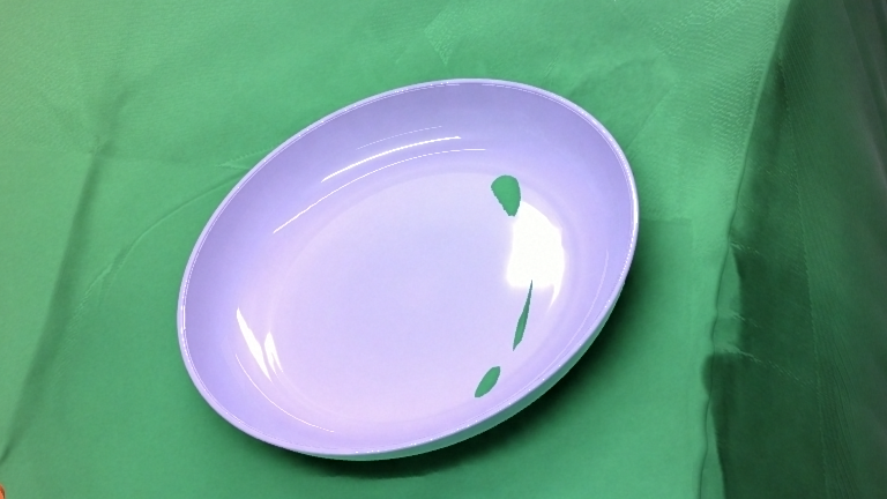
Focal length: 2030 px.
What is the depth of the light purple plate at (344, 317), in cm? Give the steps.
Physical span: about 19.9 cm
Opposite edges: (191, 380), (628, 162)
Span in the image = sqrt((628 - 191)^2 + (380 - 162)^2) = 488 px
Depth = focal length * physical span / span in the image = 2030 * 19.9 / 488 = 82.8 cm
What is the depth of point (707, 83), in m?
0.878
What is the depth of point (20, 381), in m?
0.892
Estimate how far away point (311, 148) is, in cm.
90.0
